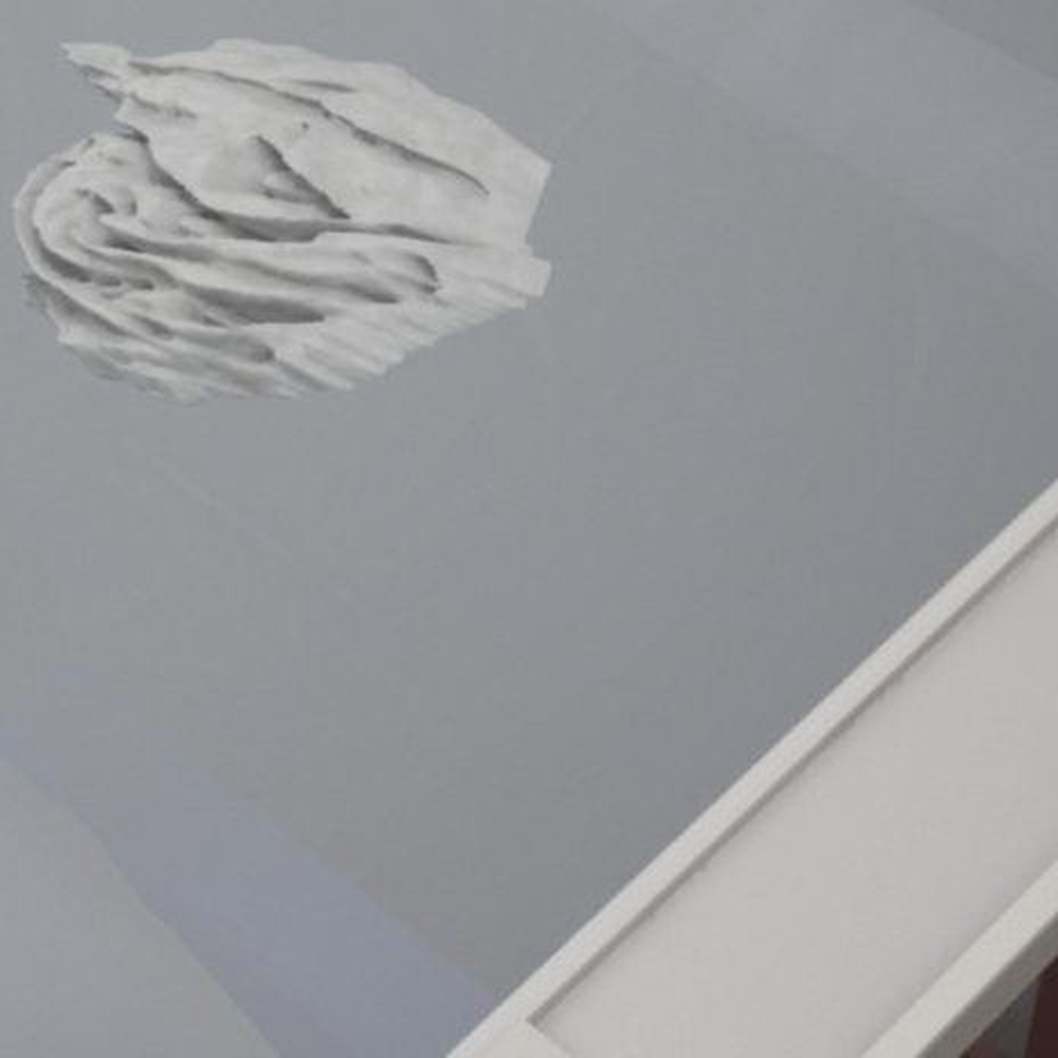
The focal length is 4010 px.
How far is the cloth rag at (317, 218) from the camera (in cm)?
167.7
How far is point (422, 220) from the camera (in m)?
1.645
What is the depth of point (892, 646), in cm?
149.6
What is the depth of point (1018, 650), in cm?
150.2
